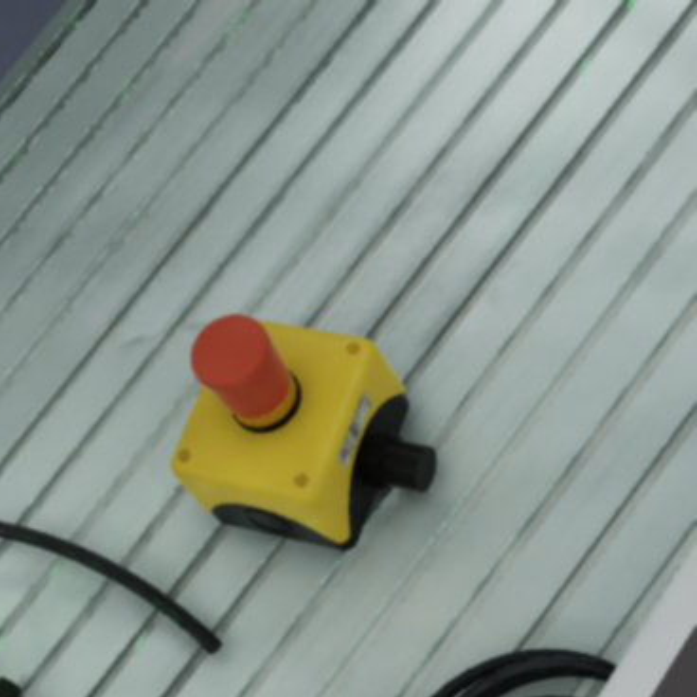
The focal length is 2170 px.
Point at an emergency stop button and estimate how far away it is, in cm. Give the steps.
Position in the image: (283, 442)
Edge pixels: (191, 413), (437, 460)
Size in the image = √((437 - 191)² + (460 - 413)²) = 250 px
Physical size ≈ 10.5 cm
Distance from the camera = focal length · physical size / size in the image = 2170 · 10.5 / 250 = 91.1 cm
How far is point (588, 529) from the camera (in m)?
0.889
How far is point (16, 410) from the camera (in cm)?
103.4
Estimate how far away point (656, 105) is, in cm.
97.8
